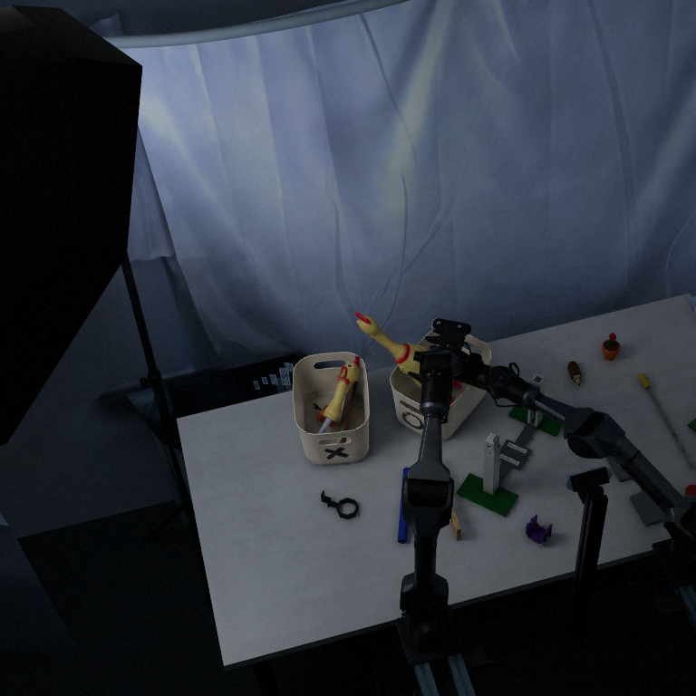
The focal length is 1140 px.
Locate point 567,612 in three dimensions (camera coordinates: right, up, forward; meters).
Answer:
(0.582, -0.700, 3.018)

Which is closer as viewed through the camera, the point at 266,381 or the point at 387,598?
the point at 387,598

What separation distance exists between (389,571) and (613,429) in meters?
0.59

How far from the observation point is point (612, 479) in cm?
268.8

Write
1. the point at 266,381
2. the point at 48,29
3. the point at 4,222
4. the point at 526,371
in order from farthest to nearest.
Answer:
the point at 266,381 > the point at 526,371 > the point at 48,29 > the point at 4,222

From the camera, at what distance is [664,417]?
9.137ft

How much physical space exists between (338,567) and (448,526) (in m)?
0.27

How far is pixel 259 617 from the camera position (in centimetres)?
252.1

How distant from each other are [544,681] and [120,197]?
4.683 ft

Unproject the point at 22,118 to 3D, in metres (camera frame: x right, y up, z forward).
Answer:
(-0.442, 0.312, 1.548)

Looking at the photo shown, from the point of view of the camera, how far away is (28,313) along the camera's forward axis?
4.956ft

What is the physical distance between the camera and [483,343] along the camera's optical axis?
110.57 inches

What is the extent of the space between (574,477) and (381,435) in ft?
2.62

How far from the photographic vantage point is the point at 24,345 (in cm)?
152.2

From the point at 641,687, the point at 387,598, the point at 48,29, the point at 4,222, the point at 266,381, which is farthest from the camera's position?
the point at 266,381

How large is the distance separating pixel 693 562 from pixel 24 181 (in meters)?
1.62

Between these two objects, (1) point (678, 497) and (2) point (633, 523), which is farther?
(2) point (633, 523)

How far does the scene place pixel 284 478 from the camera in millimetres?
2764

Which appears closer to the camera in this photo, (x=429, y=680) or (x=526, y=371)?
(x=429, y=680)

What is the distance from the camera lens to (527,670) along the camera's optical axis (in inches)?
94.68

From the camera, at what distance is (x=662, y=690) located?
7.722 ft

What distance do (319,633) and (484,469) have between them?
0.53 m

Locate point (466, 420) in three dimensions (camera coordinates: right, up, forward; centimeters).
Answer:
(29.4, -18.2, 283.6)
